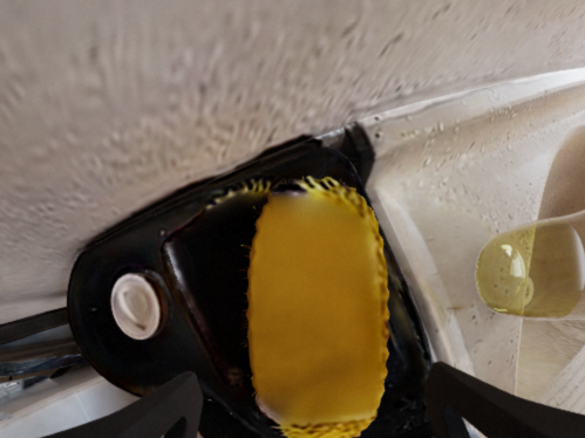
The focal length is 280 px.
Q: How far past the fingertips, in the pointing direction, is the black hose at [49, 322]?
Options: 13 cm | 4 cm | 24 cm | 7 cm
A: 7 cm
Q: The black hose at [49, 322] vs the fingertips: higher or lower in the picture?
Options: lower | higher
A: higher
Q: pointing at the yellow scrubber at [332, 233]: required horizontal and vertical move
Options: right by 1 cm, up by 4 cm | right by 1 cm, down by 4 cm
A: right by 1 cm, up by 4 cm
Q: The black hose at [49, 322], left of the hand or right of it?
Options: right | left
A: left
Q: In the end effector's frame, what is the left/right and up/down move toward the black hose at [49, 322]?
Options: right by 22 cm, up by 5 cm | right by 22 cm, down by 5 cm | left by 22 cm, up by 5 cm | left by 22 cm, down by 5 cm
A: left by 22 cm, down by 5 cm
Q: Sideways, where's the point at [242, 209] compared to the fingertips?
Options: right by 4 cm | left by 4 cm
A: left by 4 cm
